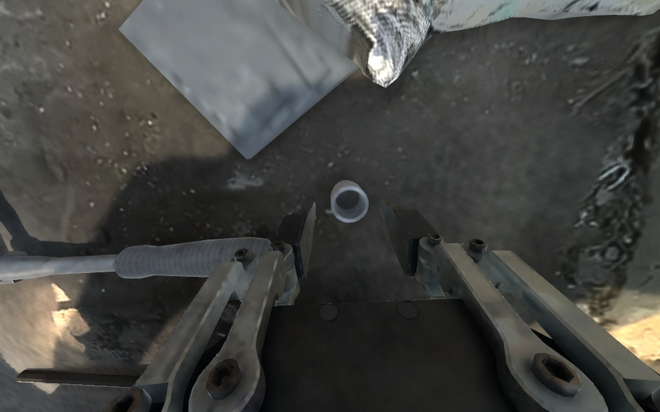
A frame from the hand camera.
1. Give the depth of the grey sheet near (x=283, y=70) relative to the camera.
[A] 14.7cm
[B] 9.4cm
A
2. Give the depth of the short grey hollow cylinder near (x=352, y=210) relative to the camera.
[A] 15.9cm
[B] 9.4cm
A
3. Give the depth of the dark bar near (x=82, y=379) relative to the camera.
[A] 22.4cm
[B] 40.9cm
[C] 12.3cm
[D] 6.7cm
A
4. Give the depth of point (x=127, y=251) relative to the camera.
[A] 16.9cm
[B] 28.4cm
A
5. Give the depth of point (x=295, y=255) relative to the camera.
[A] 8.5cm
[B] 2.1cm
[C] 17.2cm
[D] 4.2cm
A
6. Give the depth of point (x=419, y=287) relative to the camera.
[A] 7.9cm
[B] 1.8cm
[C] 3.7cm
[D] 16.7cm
A
